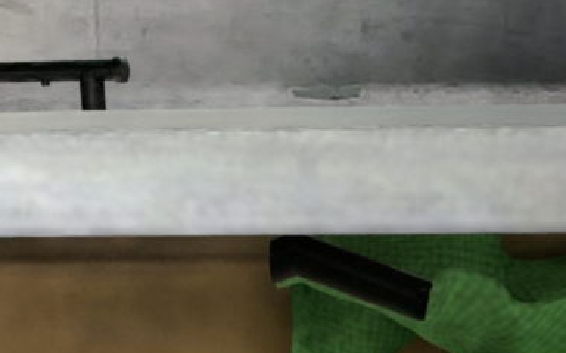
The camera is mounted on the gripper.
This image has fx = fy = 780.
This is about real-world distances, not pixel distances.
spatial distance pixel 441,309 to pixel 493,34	54.4 cm
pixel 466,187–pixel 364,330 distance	8.3 cm
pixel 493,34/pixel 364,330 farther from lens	Pixel 493,34
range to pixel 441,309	12.3 cm
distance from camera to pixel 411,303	12.1 cm
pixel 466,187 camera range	9.3 cm
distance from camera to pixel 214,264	18.0 cm
